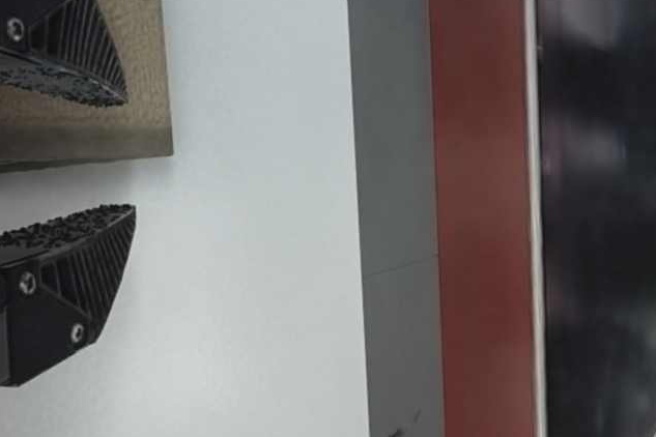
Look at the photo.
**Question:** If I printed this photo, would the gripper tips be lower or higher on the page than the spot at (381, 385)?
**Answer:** Higher

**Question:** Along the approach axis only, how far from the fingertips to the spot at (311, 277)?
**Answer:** Around 12.2cm

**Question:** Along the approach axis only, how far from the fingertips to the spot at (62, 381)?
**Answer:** Around 1.0cm

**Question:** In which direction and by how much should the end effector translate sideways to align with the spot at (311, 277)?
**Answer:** 4.6cm right

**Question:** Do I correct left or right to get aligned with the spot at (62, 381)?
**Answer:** Left

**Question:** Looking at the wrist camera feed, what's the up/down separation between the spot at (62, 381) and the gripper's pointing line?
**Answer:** 8.0cm down

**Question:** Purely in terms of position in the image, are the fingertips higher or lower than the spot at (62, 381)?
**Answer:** Higher

